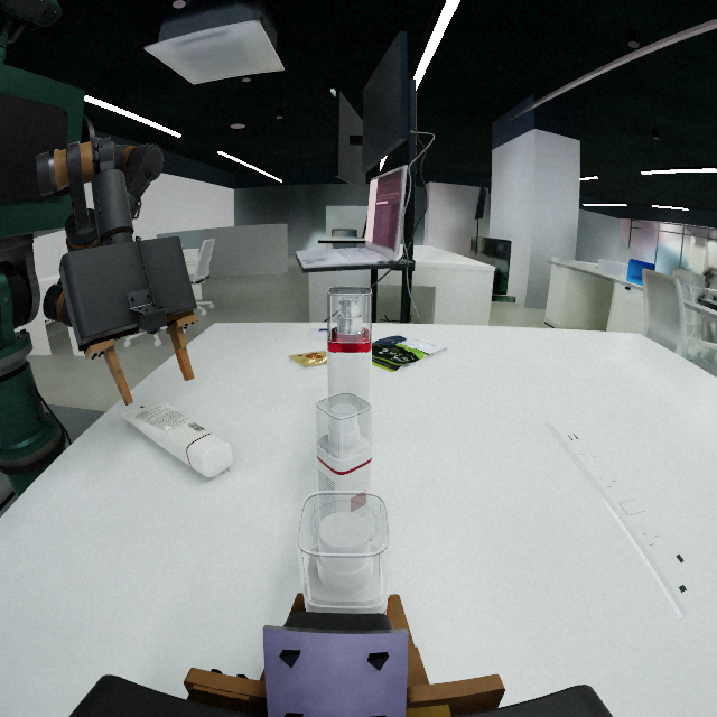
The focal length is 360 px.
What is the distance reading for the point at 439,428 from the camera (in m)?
0.391

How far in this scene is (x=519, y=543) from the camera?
0.229 metres

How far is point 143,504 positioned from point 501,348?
0.629 m

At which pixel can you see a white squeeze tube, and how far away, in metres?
(175, 438), 0.307 metres

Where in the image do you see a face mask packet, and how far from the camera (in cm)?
[394, 357], 58.1 cm

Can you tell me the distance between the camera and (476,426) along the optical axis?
394mm

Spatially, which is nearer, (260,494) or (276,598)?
(276,598)

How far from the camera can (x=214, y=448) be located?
0.963ft

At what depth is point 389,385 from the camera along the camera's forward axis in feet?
1.623

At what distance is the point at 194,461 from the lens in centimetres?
29.0

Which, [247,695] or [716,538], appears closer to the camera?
[247,695]

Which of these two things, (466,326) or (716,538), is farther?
(466,326)

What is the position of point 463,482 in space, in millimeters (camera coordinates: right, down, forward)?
(96, 114, 303)

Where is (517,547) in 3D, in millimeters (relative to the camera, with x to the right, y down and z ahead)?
(121, 144, 226)

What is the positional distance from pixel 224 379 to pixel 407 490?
1.086 ft

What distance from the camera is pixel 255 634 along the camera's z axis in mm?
162

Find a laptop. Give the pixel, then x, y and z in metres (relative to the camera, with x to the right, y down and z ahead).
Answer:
(381, 188), at (0.068, -0.503, 0.971)

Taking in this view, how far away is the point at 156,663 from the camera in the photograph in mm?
128

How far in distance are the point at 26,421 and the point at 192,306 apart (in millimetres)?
344

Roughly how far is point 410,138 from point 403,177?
0.228 meters
